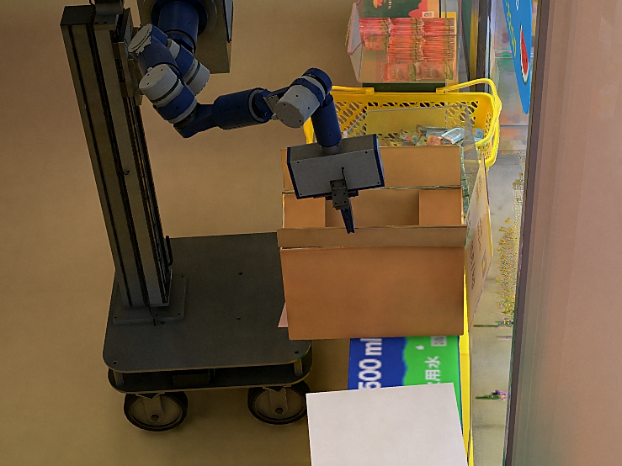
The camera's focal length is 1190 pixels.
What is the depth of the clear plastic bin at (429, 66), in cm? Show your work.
True size ≈ 31.4 cm
Edge pixels: (345, 33), (461, 33)
Size in pixels = 461 - 345 = 116 px
Depth = focal length * true size / size in pixels = 1190 * 31.4 / 116 = 322.1 cm
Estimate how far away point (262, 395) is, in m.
3.322
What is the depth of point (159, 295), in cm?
319.8
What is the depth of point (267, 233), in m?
3.496
